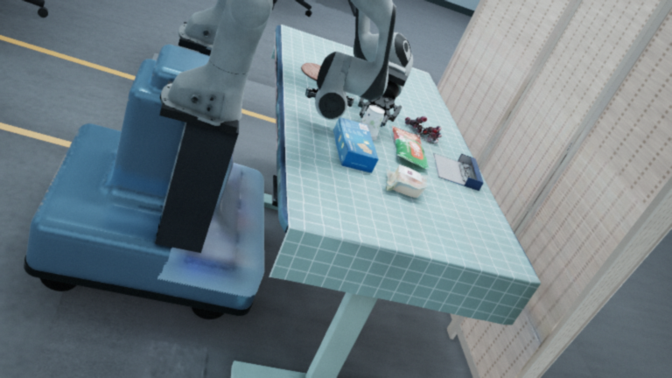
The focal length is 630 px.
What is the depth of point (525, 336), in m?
2.09
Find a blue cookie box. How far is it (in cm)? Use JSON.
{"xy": [363, 151], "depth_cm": 176.8}
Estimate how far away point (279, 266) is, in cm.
149.1
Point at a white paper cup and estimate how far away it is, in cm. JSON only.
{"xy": [374, 111], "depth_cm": 192.4}
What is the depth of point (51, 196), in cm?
190.7
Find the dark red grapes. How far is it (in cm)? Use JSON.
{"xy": [433, 137], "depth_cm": 211.6}
